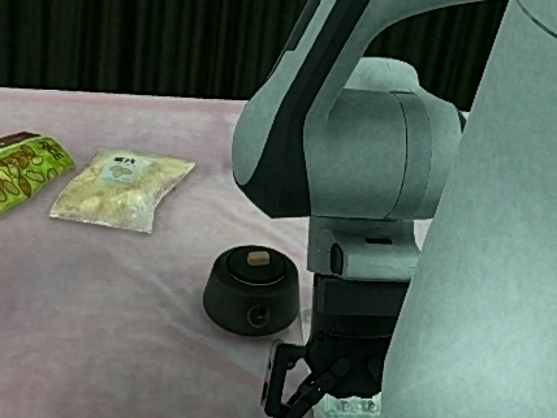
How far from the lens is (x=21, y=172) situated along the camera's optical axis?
126.1 centimetres

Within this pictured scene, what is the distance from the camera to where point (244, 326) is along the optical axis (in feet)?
3.604

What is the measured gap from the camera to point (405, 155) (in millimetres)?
794

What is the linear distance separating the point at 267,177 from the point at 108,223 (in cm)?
48.8

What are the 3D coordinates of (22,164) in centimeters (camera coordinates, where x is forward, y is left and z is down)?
(126.4, 27.7, -4.9)

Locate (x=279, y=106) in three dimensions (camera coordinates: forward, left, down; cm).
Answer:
(76.6, -0.1, -7.1)

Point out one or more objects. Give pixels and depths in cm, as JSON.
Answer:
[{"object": "black pot", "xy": [262, 310], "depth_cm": 106.4}]

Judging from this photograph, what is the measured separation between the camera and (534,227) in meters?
0.523

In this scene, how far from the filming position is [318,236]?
35.75 inches

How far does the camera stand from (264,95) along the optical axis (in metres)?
0.786

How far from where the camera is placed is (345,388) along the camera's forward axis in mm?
924

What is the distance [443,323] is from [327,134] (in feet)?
0.860

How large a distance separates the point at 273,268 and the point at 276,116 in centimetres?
36.3

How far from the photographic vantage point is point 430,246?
1.857 feet
